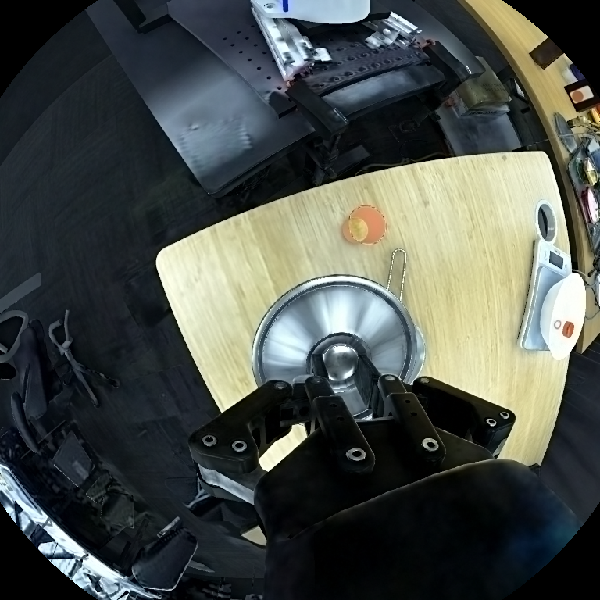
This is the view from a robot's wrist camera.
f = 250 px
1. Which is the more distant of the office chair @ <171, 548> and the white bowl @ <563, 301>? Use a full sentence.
When the office chair @ <171, 548> and the white bowl @ <563, 301> are compared by camera distance, the farther is the office chair.
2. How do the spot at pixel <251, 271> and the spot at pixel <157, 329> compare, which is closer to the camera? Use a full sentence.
Between the spot at pixel <251, 271> and the spot at pixel <157, 329>, the one that comes first in depth is the spot at pixel <251, 271>.
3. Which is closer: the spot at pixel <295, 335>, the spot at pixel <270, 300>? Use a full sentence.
When the spot at pixel <295, 335> and the spot at pixel <270, 300> are compared by distance to the camera, the closer is the spot at pixel <295, 335>.
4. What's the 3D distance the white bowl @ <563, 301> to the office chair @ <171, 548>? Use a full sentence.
The white bowl @ <563, 301> and the office chair @ <171, 548> sit about 173.8 cm from each other.
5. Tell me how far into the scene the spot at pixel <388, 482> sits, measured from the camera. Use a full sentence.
The spot at pixel <388, 482> sits 5.6 cm from the camera.
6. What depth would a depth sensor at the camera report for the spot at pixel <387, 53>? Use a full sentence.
The photo places the spot at pixel <387, 53> at a depth of 23.5 cm.
